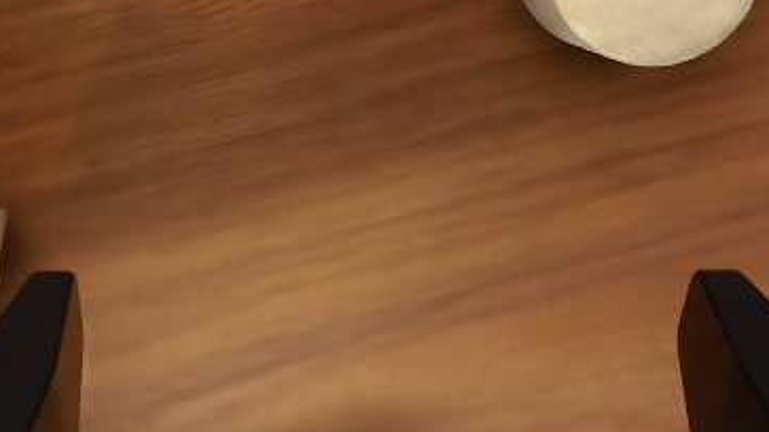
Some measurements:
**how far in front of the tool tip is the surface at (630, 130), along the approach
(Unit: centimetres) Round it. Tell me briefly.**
8 centimetres along the approach axis.

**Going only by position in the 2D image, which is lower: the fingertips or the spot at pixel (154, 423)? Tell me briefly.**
The spot at pixel (154, 423) is lower in the 2D image.

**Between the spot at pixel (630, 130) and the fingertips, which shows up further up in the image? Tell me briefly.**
In the image, the spot at pixel (630, 130) appears further up.

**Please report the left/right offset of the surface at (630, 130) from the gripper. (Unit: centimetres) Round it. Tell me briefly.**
Estimate: 5 centimetres right.

